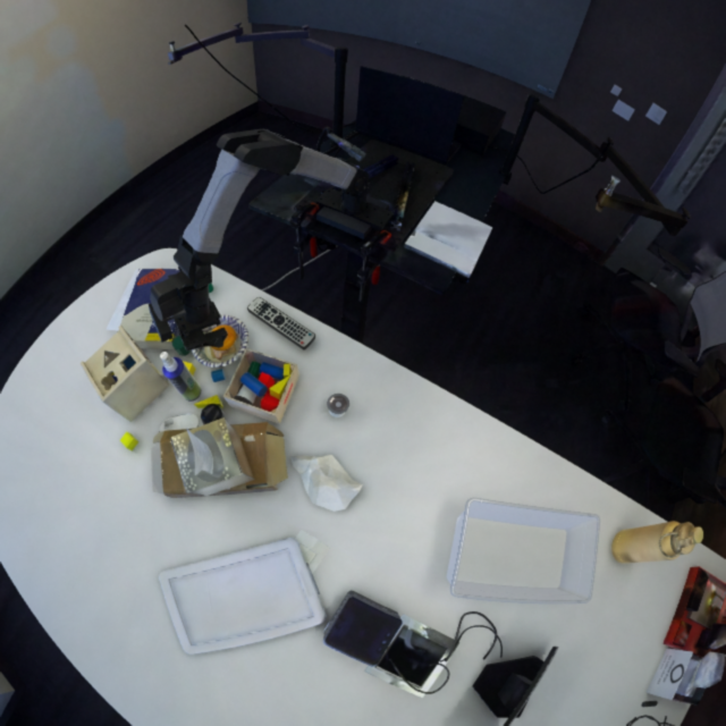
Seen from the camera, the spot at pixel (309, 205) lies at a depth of 36.4 inches.
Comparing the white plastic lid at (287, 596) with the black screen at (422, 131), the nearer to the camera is the white plastic lid.
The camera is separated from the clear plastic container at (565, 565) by 28.2 inches.
